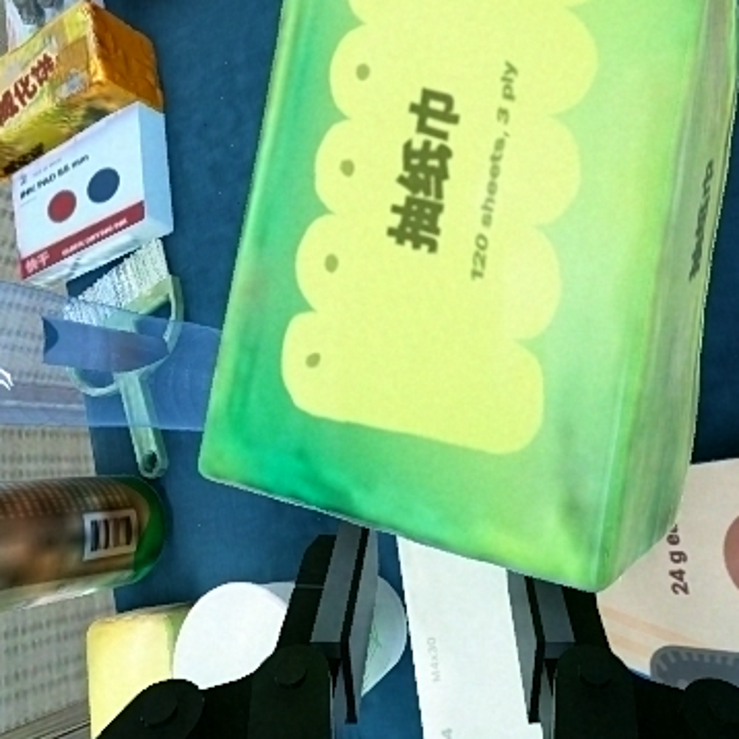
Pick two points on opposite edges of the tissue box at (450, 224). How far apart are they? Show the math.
Actual size ≈ 10.5 cm
Endpoints: (250, 188), (709, 271)
Size in pixels = sqrt((709 - 250)^2 + (271 - 188)^2) = 466 px
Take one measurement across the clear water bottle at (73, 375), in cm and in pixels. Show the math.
Actual size ≈ 5.2 cm
Endpoints: (65, 424), (87, 301)
Size in pixels = sqrt((87 - 65)^2 + (424 - 301)^2) = 125 px
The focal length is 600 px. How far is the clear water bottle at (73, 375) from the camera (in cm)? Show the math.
Depth = focal length * actual size / size in pixels = 600 * 5.2 / 125 = 25.0 cm
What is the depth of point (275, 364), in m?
0.128
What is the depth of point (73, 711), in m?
0.929
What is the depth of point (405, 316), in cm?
11.5
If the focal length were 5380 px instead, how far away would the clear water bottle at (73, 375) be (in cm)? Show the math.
Depth = focal length * actual size / size in pixels = 5380 * 5.2 / 125 = 223.8 cm
